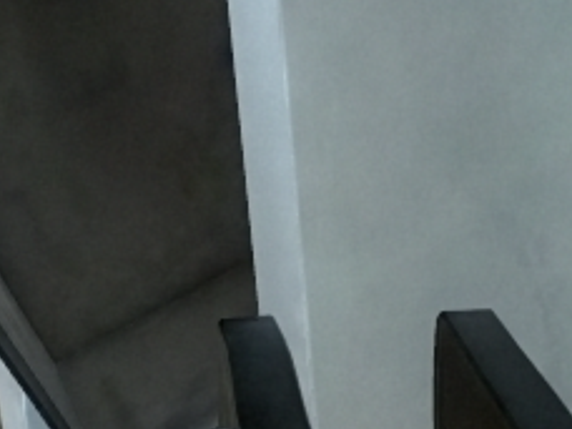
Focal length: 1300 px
Question: The surface at 457,287 vs the surface at 23,109: is the first one farther from the camera?
A. No
B. Yes
Answer: A.

Question: Could you estimate how far the surface at 467,84 is from the camera?
A. 0.254 m
B. 0.059 m
C. 0.123 m
D. 0.029 m
Answer: A.

Question: Tell me the distance between the camera and the surface at 317,43.
A. 0.240 m
B. 0.163 m
Answer: A.

Question: Quick one: depth of the surface at 227,390?
A. 0.153 m
B. 0.293 m
Answer: A.

Question: Between the surface at 317,43 and the surface at 457,287, how far is it?
A. 0.062 m
B. 0.042 m
Answer: A.

Question: How far do you reckon the surface at 171,337 is from the surface at 227,390?
A. 0.300 m
B. 0.509 m
Answer: A.

Question: How far does the camera sit from the surface at 555,422?
A. 0.137 m
B. 0.097 m
Answer: A.

Question: From the camera, how far is the surface at 171,337?
A. 0.859 m
B. 0.450 m
Answer: B.

